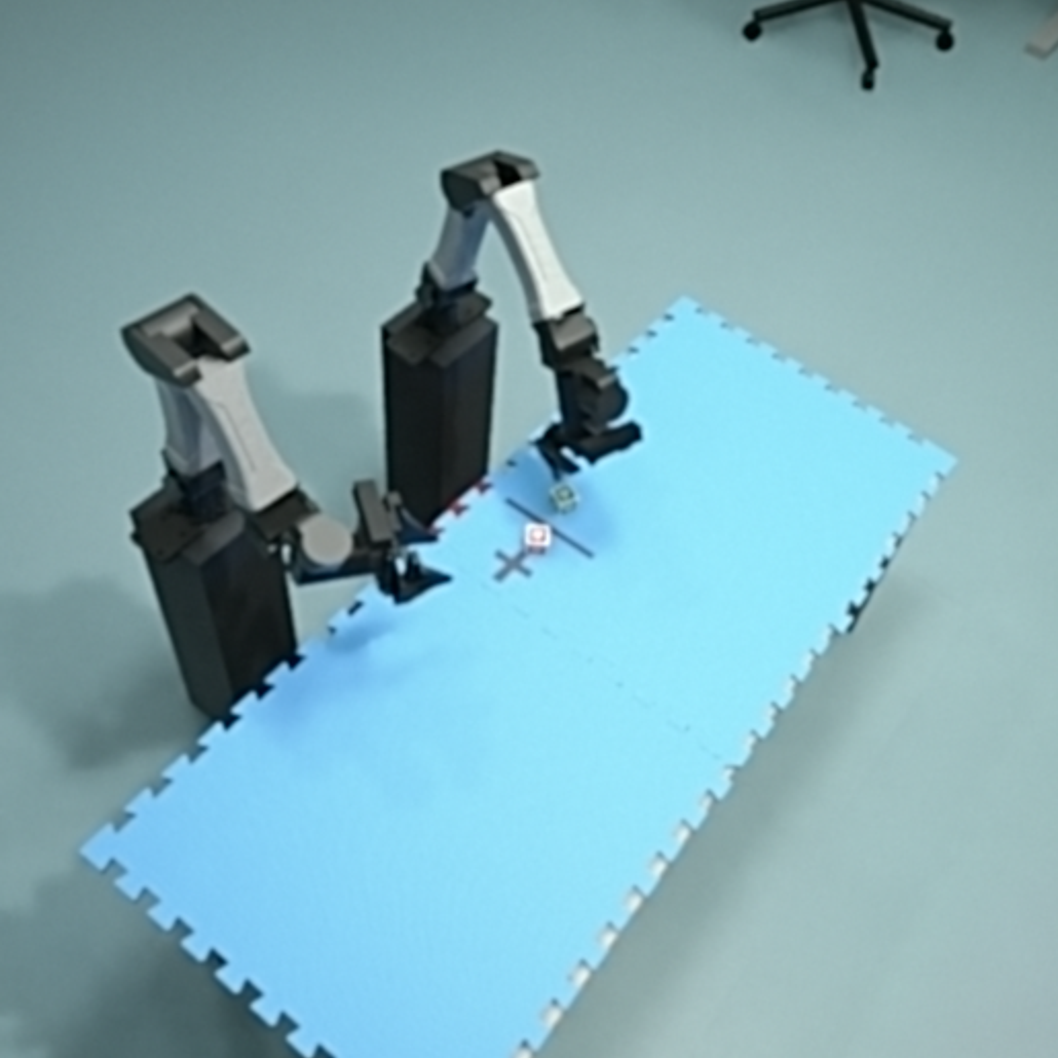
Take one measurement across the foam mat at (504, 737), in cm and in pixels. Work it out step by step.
Real span ≈ 131.0 cm
Edge pixels: (256, 1012), (827, 381)
Span in pixels = √((827 - 256)² + (1012 - 381)²) = 851 px
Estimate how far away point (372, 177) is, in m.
3.04
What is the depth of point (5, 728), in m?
2.02
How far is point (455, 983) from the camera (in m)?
1.40
